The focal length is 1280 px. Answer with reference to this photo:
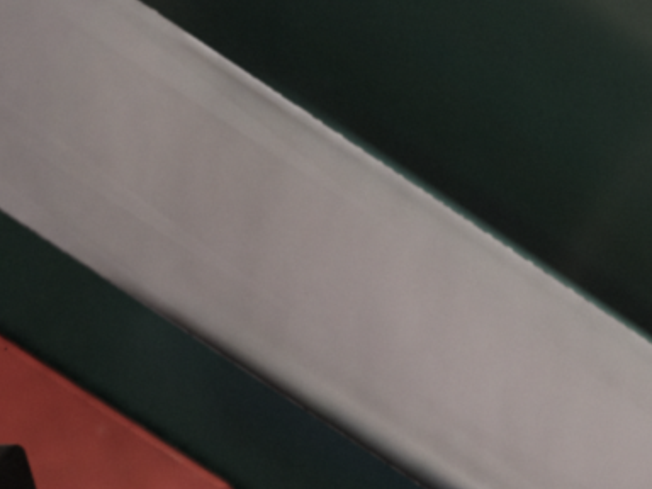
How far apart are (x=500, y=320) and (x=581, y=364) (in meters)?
0.015

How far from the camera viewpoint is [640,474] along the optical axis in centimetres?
20.8

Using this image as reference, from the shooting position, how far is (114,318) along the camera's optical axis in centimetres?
21.5

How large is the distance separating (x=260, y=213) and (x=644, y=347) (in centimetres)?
6.7

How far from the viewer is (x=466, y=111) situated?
8.84 inches

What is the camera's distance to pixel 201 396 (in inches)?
8.43

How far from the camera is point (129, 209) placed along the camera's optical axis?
21.0 centimetres

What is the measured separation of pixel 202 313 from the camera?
208 mm

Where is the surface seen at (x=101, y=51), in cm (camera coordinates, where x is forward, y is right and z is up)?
(21.3, -3.6, 3.1)

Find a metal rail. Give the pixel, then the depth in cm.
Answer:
(523, 447), 20.8 cm

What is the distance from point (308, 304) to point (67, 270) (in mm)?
39

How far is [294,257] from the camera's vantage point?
0.210 meters

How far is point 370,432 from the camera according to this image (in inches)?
8.15

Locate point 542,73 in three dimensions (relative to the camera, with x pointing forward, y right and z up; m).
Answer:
(0.226, 0.039, 0.031)
